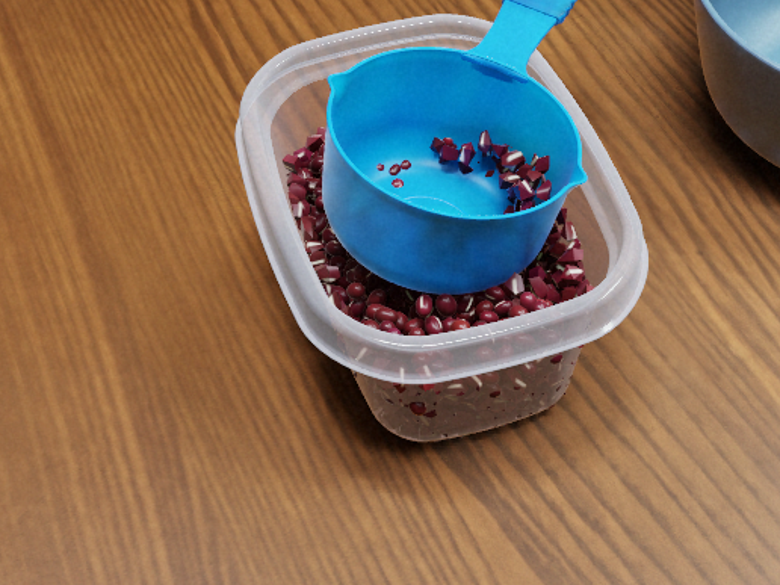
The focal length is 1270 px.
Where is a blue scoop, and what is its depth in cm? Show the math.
Position in the image: (498, 92)
Edges: (326, 128), (575, 124)
Apparent span = √((575 − 326)² + (128 − 124)²) = 249 px
Physical span ≈ 8.6 cm
Distance from the camera = focal length × physical span ÷ apparent span = 1270 × 8.6 ÷ 249 = 43.9 cm
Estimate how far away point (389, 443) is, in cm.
44.7
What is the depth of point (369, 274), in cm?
43.9
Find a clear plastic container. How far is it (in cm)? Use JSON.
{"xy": [608, 254], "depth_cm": 41.6}
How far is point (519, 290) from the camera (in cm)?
42.7
